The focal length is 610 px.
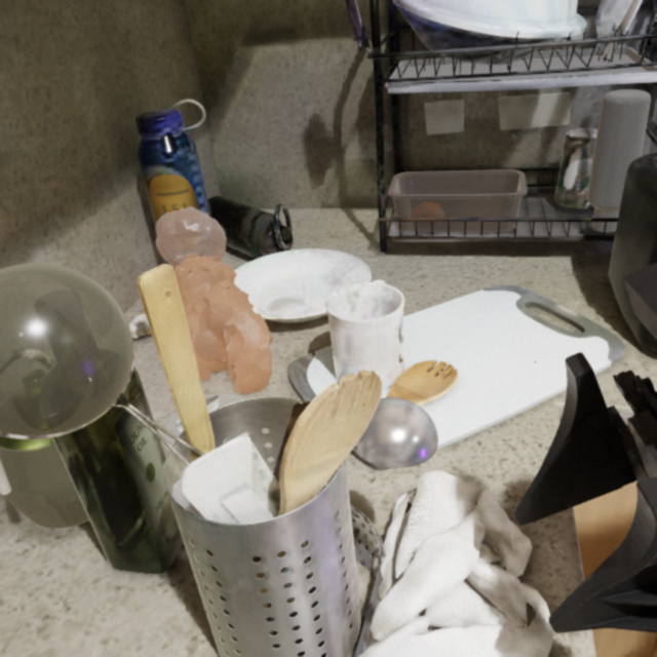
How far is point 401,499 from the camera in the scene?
1.896 feet

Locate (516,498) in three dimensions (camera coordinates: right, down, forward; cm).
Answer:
(17.8, 16.1, 58.1)

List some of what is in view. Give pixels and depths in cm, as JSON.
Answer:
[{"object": "steel utensil holder", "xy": [329, 595], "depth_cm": 41.3}, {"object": "dish rack", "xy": [429, 71], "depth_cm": 103.3}, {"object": "wooden spatula", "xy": [163, 307], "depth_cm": 37.7}]

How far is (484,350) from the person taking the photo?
779 millimetres

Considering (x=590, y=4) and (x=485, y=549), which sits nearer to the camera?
(x=485, y=549)

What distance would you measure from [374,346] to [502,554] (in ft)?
0.885

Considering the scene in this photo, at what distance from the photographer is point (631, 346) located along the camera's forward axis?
772 mm

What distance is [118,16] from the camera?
928 mm

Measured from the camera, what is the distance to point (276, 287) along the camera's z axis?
3.244 feet

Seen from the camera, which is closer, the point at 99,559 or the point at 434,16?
the point at 99,559

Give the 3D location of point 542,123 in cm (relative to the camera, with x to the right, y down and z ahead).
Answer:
(38.8, -37.1, 111.3)

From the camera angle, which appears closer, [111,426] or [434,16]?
[111,426]

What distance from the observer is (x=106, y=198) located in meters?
0.912

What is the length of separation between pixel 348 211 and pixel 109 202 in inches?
19.96

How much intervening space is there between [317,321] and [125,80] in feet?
1.584

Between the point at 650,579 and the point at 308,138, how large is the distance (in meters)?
1.060

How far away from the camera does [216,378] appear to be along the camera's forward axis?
0.796 metres

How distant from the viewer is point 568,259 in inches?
39.07
